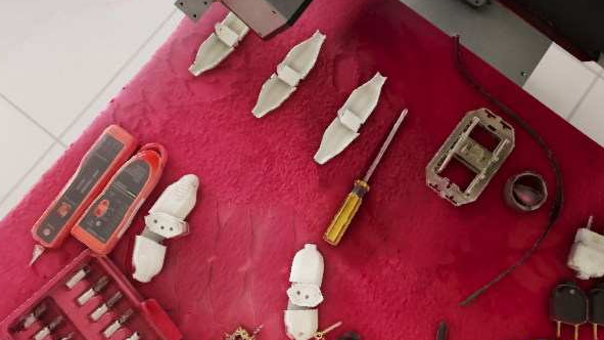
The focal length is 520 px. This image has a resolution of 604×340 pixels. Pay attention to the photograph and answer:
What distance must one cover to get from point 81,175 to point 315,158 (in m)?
0.256

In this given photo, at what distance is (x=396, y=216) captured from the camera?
58.0 centimetres

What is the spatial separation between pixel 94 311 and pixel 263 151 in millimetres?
248

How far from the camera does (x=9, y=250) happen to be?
0.565 metres

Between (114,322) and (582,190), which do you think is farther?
(582,190)

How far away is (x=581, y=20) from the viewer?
14.33 inches

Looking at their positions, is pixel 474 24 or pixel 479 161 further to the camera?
pixel 474 24

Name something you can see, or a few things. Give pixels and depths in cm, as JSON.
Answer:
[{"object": "white plug adapter", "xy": [597, 246], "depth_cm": 56.2}, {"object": "white plug housing", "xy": [302, 60], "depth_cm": 61.2}, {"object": "red bit case", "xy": [148, 314], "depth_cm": 53.2}, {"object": "orange cable tester", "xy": [108, 227], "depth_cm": 54.4}]

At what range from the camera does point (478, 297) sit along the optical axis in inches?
22.17

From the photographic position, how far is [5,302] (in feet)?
1.818

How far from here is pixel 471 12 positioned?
3.570 ft

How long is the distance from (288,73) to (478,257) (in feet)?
0.979

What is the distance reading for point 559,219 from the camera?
1.909ft

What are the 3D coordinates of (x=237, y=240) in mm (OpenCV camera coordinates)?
(-71, 78, 572)

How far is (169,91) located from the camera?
1.986ft

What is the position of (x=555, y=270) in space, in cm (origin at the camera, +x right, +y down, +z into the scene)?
(28.1, 11.1, 57.0)

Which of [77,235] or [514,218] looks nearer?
[77,235]
